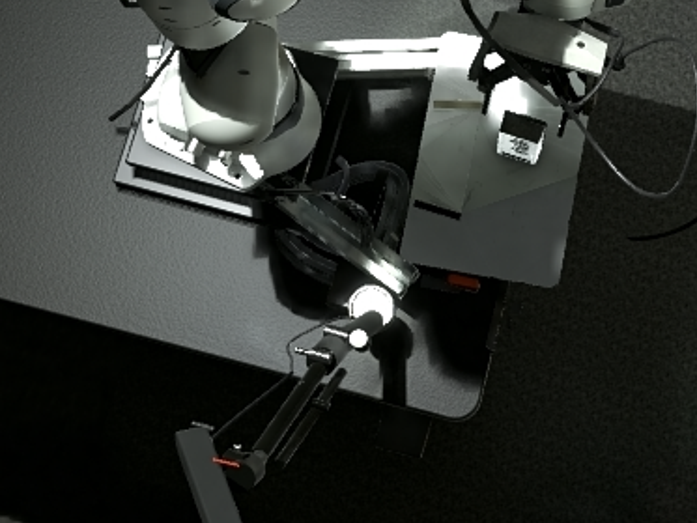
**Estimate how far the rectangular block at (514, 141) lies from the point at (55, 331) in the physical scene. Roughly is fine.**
I get 1.3m.

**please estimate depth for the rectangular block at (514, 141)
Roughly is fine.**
It's about 2.5m away.

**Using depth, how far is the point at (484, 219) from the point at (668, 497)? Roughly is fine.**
Around 1.0m.

